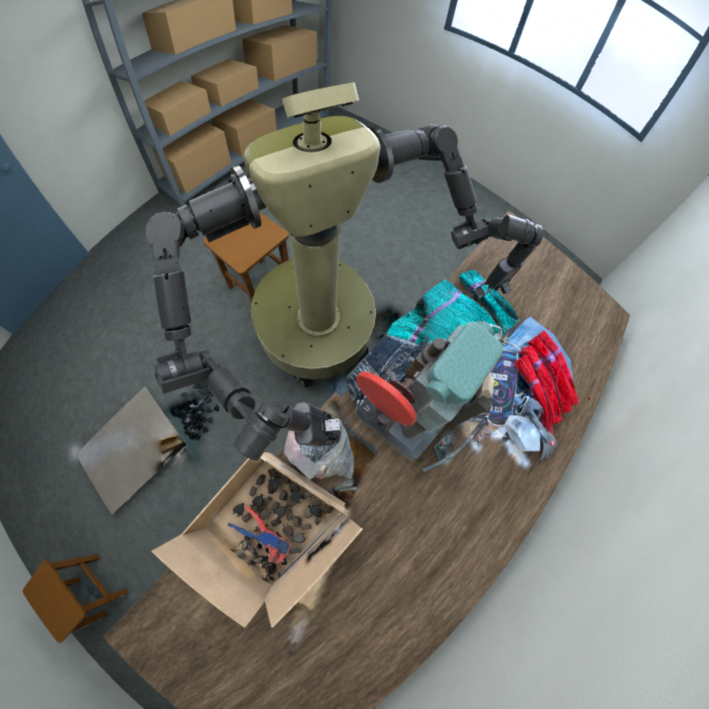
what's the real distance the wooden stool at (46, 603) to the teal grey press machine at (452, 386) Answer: 1.95 metres
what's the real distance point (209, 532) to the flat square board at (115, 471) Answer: 1.06 metres
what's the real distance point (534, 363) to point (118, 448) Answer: 2.00 metres
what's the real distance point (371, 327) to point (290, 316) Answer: 0.37 metres
